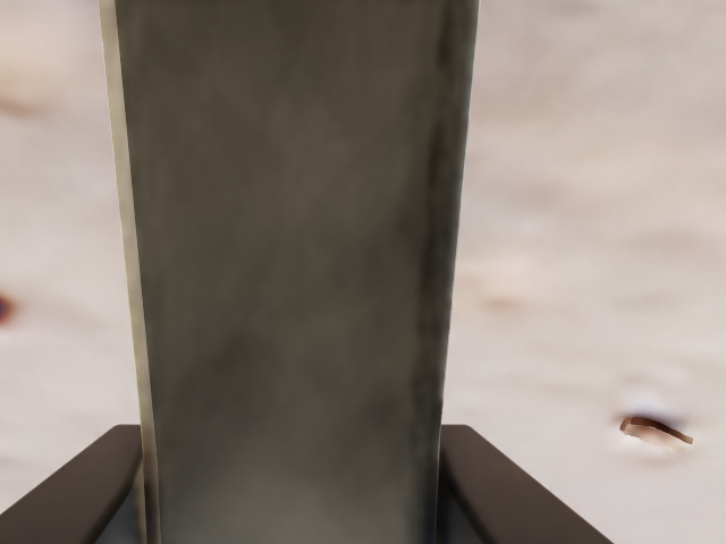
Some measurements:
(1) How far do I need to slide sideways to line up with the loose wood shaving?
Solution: Right: 61 millimetres.
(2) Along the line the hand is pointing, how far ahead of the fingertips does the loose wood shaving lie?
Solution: Approx. 54 millimetres.
